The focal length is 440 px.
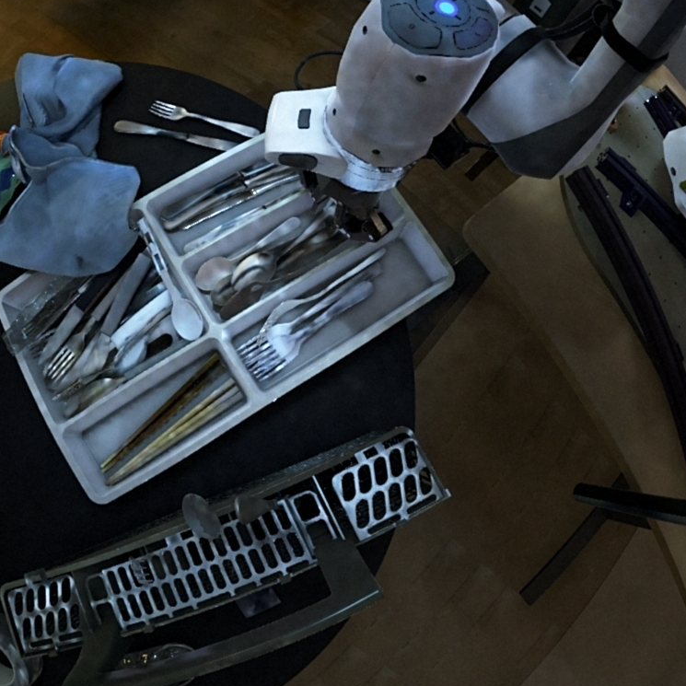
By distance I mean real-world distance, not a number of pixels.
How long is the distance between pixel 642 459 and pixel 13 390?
772mm

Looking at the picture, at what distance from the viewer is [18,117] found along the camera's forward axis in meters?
0.496

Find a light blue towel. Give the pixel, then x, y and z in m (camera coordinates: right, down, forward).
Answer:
(62, 227), at (-0.323, -0.136, 0.430)

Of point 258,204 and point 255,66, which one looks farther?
point 255,66

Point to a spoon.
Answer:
(253, 271)

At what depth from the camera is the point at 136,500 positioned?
46.1cm

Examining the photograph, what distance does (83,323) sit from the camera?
0.462 metres

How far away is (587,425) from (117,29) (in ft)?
7.749

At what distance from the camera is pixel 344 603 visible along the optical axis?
0.866 feet

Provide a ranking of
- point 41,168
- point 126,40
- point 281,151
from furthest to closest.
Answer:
point 126,40
point 41,168
point 281,151

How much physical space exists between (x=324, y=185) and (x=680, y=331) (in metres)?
0.476

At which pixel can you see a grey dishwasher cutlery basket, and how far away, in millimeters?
(101, 601), 320 millimeters

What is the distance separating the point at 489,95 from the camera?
272 mm

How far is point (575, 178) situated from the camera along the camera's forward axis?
0.435 m

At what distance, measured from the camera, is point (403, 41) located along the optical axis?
200mm

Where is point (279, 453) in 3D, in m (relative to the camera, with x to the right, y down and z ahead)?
(-0.073, 0.129, 0.502)

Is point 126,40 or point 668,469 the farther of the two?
point 126,40

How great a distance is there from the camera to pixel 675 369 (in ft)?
1.367

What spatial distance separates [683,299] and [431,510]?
982mm

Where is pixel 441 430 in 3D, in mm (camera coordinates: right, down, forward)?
(299, 261, 1299)
